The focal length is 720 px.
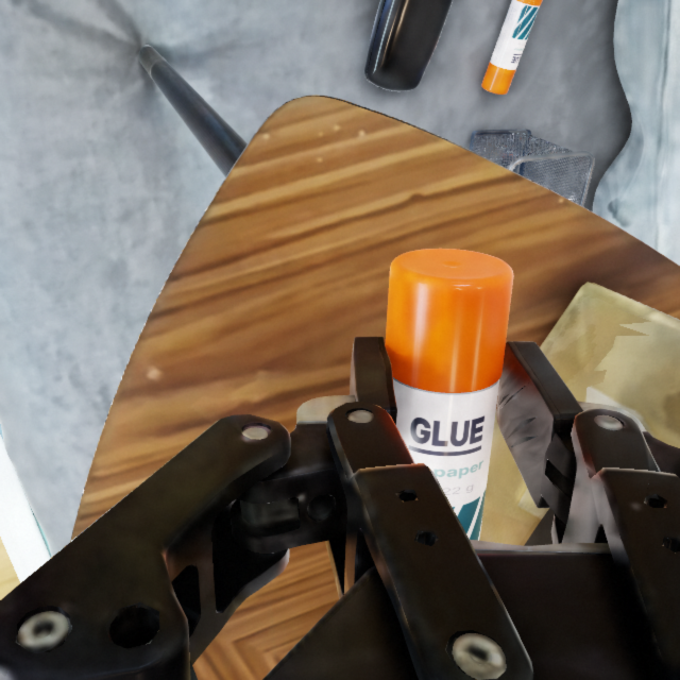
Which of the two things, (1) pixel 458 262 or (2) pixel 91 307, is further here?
(2) pixel 91 307

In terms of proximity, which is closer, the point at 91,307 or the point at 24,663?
the point at 24,663

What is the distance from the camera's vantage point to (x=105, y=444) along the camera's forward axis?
0.222 metres

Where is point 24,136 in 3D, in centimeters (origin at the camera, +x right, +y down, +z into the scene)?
(-27.2, -17.5, 61.9)

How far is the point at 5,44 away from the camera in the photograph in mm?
587

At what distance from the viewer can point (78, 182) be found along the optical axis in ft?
2.128

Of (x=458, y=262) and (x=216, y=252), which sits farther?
(x=216, y=252)

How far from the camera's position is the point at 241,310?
22.1 cm

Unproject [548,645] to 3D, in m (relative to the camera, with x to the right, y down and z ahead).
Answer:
(0.024, 0.035, 0.082)

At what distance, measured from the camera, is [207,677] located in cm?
27.2

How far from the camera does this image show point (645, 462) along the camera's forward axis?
0.379 ft

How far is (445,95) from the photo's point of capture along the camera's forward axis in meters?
0.730

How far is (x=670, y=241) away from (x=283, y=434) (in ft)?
2.296

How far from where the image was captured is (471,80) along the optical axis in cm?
73.0

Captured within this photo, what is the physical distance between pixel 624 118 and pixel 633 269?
619 mm

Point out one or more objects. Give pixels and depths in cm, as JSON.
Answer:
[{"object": "black glasses case", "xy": [417, 21], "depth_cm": 64.8}, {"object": "glue stick", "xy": [516, 24], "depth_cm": 68.4}]

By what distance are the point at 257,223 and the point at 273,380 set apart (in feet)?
0.172

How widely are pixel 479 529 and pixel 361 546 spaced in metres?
0.083
